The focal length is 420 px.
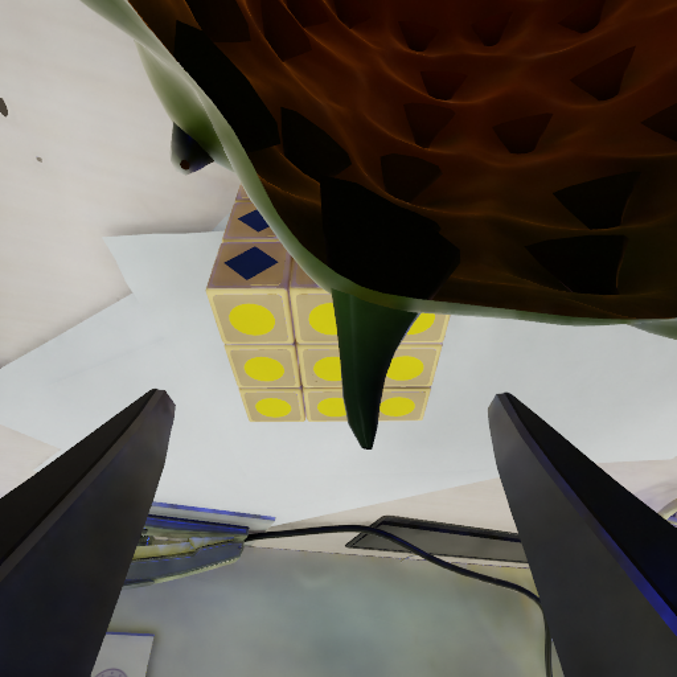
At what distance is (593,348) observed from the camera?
0.196m

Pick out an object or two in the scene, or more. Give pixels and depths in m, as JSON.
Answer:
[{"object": "black cable", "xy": [261, 536], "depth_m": 0.409}, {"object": "loose sheet", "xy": [89, 345], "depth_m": 0.194}, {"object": "white paper sheet", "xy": [146, 370], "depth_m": 0.208}]

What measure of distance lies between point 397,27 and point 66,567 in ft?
0.415

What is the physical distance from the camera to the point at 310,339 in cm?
10.4

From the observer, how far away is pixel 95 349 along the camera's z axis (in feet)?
0.646

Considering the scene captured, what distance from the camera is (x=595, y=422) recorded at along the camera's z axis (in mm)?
248

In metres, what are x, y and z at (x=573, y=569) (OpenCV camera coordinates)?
(0.043, 0.043, 0.078)

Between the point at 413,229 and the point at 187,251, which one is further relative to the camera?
the point at 187,251

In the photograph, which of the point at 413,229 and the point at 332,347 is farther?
the point at 332,347

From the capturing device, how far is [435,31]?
3.55 inches

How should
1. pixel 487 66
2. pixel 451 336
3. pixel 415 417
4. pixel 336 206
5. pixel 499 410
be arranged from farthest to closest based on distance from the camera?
pixel 451 336 > pixel 415 417 > pixel 499 410 > pixel 487 66 > pixel 336 206

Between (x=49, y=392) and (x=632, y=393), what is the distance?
0.313 metres

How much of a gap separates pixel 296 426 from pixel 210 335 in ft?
0.286

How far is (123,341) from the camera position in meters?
0.193

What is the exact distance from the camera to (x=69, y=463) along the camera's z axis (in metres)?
0.084

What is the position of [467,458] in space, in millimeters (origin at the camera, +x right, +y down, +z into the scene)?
(86, 80, 280)

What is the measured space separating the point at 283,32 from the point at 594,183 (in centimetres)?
4.7

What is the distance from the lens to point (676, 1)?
0.068 metres
